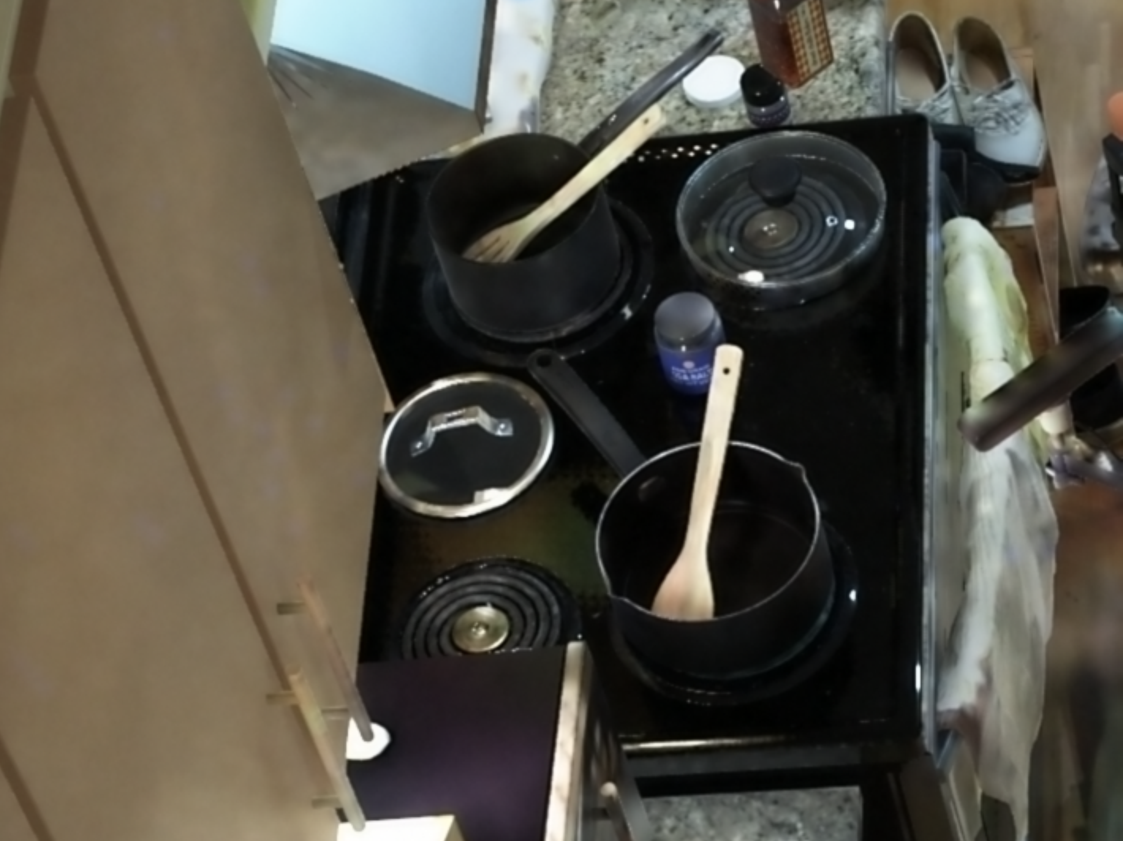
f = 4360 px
Measured across, the glass lid at <775, 181> comes to 0.7 ft.
The distance from the camera to the glass lid at <775, 181> is 13.9 ft.
